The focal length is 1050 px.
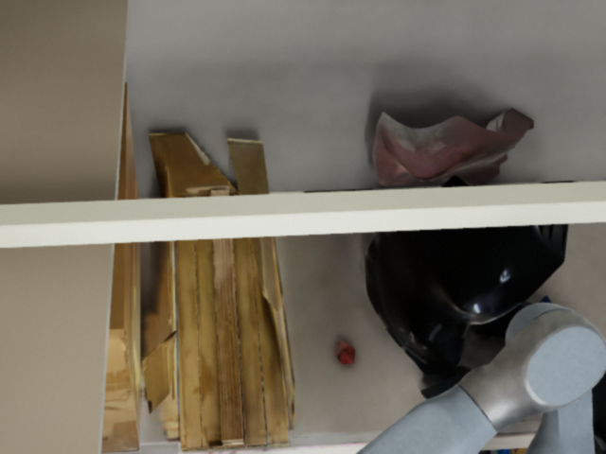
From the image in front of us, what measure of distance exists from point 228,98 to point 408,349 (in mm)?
517

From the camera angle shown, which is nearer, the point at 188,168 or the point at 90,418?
the point at 90,418

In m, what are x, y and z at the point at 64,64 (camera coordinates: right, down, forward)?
(-0.334, -0.228, 1.480)

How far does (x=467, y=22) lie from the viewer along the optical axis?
1.710 metres

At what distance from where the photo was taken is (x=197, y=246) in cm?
182.3

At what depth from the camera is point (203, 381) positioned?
1.642 m

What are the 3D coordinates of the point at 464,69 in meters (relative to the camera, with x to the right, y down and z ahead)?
(0.273, -0.267, 1.784)

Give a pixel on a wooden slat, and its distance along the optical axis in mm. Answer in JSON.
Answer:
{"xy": [270, 394], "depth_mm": 1631}

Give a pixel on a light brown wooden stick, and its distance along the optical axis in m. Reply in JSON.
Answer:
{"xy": [229, 359], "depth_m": 1.651}

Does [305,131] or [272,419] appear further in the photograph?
[305,131]

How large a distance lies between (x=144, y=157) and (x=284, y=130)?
0.254m

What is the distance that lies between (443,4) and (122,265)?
676 millimetres

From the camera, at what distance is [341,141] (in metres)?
1.882

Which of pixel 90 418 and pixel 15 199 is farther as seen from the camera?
pixel 15 199

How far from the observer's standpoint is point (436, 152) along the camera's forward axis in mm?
1648

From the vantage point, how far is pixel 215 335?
170.1 cm

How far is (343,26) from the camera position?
169.3cm

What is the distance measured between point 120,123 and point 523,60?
2.400 feet

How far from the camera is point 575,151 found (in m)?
1.959
